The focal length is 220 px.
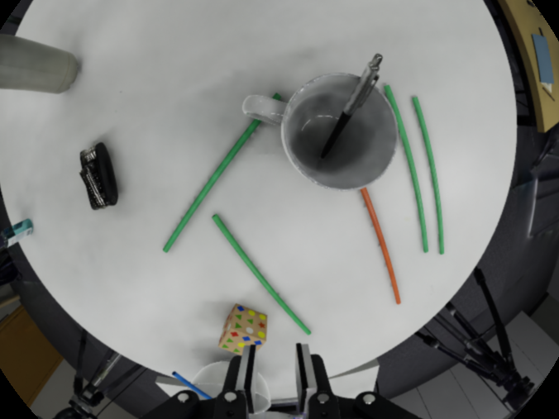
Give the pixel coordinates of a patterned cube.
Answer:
(244, 333)

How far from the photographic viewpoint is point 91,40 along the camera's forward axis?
0.591 ft

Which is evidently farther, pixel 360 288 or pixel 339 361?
pixel 339 361

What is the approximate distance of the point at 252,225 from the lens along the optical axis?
0.902 ft

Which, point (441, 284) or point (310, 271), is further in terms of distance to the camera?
point (441, 284)

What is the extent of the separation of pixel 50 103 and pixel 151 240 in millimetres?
318

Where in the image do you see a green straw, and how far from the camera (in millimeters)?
(202, 194), 253 millimeters

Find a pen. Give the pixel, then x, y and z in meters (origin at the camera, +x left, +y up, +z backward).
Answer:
(366, 79), at (-0.061, 0.089, -0.128)

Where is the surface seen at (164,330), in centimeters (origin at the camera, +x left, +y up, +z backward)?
(21.4, -22.9, -33.8)

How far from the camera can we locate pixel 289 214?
272 mm

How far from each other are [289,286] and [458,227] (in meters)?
0.293

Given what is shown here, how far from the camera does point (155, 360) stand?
1.233 feet

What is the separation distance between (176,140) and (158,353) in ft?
1.440

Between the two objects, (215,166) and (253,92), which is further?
(215,166)

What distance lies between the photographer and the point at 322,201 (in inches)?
10.53

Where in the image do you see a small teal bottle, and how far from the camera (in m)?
(25, 229), 0.246 m

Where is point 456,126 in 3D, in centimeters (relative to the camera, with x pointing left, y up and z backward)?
(-26.1, 11.8, -23.8)

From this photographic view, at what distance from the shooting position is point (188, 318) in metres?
0.326

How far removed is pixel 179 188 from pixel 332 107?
20.3cm

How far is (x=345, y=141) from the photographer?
23.3cm

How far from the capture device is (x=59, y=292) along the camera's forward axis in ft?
1.062
